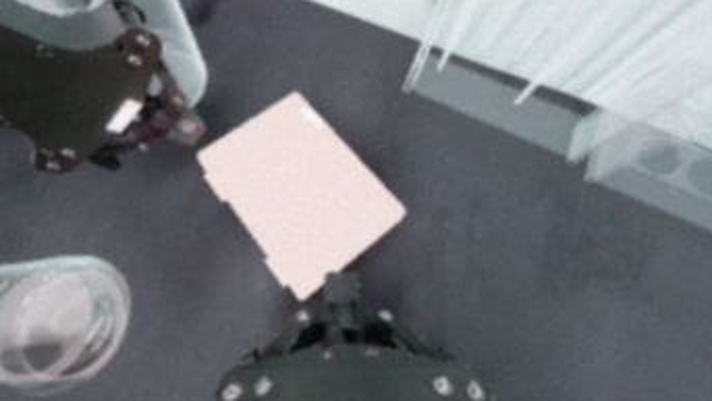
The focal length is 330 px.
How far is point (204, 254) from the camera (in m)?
0.25
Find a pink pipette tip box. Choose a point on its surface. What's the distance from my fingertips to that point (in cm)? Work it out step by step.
Where the fingertips would meet: pixel (340, 283), depth ≈ 17.5 cm
Pink pipette tip box: pixel (316, 206), depth ≈ 20.5 cm
Forward = object depth - fingertip depth = 20.5 - 17.5 = 3.0 cm
Right of the fingertips ≈ -1.2 cm
Down from the fingertips ≈ -3.8 cm
Total distance = √(forward² + right² + down²) = √(3.0² + (-1.2)² + (-3.8)²) = 5.0 cm
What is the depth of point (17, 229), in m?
0.25
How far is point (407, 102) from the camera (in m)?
0.30
